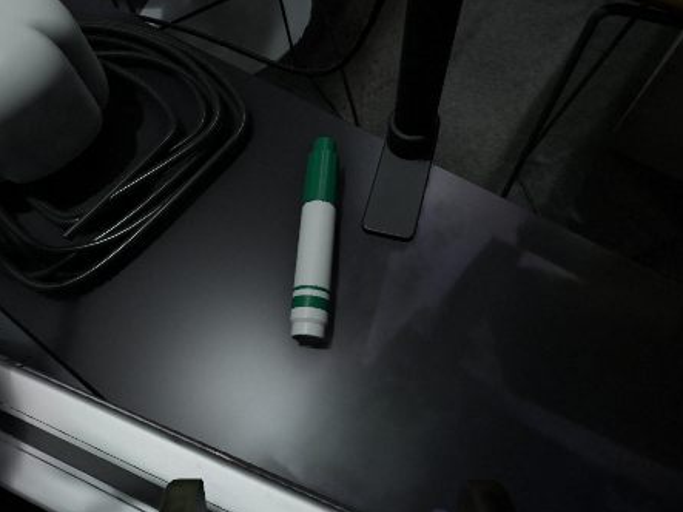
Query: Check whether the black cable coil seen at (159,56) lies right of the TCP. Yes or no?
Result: no
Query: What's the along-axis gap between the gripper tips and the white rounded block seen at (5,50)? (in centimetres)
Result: 18.1
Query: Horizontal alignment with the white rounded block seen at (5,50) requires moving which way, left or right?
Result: left
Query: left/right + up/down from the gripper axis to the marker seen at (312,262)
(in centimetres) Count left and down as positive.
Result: -0.2, +2.3
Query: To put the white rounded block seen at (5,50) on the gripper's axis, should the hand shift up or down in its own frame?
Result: up
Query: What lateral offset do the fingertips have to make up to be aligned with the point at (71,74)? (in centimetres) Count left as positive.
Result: +12.4
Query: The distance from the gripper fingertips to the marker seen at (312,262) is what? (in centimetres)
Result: 14.5
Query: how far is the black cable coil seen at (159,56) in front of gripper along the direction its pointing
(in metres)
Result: 0.284
